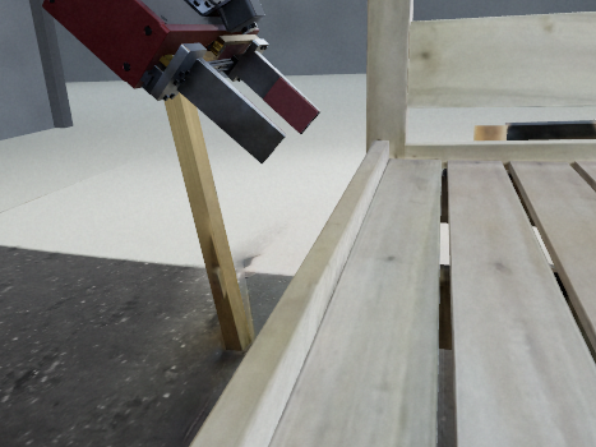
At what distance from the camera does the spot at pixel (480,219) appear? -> 436 mm
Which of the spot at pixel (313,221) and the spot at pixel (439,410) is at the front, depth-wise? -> the spot at pixel (439,410)
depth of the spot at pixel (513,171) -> 587 mm
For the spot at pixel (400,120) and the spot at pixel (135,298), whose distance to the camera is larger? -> the spot at pixel (135,298)
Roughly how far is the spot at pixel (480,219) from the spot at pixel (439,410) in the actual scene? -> 455 mm
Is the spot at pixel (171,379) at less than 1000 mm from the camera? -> yes
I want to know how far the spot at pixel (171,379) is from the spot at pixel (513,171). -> 640 mm
